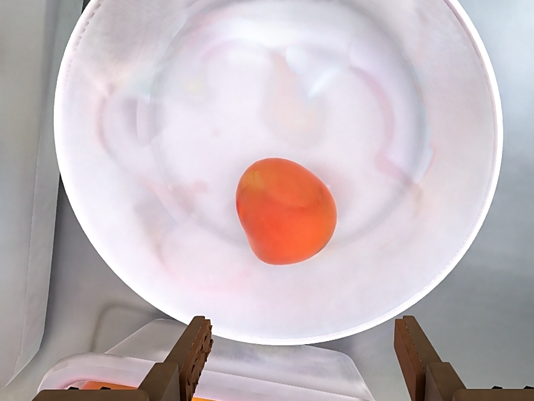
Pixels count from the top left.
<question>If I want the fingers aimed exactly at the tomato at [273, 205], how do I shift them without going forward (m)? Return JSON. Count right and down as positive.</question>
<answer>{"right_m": -0.015, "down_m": -0.037}</answer>
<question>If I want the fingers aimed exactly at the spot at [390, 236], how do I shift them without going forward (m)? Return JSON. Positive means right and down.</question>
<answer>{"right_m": 0.048, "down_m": -0.009}</answer>
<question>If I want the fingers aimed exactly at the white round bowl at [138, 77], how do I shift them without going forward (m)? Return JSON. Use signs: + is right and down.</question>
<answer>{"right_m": -0.086, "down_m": -0.097}</answer>
